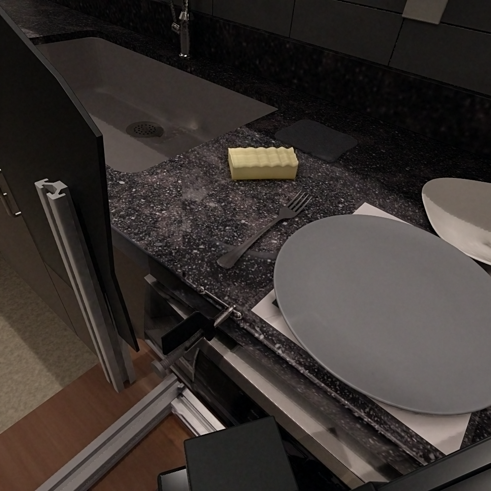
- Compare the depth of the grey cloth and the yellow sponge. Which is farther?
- The grey cloth.
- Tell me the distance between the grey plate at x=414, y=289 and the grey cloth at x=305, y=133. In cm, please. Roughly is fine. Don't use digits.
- Forty centimetres.
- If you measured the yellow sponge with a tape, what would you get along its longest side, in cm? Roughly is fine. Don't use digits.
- Eleven centimetres.
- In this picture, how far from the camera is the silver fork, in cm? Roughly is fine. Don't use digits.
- Forty-two centimetres.
